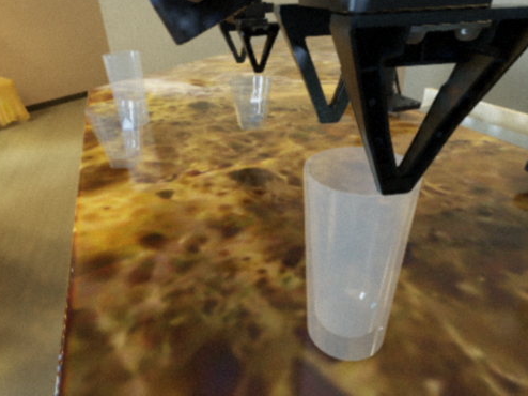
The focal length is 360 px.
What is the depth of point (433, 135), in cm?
14.6
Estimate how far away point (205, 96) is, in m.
0.904
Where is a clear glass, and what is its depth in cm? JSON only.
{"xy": [250, 95], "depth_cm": 62.9}
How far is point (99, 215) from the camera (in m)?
0.429
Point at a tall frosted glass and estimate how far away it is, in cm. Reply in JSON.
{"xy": [371, 249], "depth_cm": 19.9}
